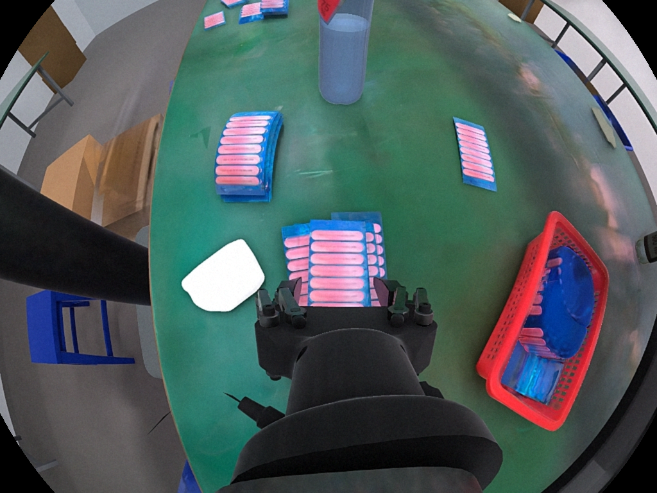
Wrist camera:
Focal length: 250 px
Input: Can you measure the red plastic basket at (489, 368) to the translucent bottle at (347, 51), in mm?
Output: 367 mm.
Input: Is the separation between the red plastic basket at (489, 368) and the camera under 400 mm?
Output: Yes.
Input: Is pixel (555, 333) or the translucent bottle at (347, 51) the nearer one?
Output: Pixel (555, 333).
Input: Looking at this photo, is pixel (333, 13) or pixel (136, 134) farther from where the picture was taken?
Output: Pixel (136, 134).
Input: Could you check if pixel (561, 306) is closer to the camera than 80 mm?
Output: No.
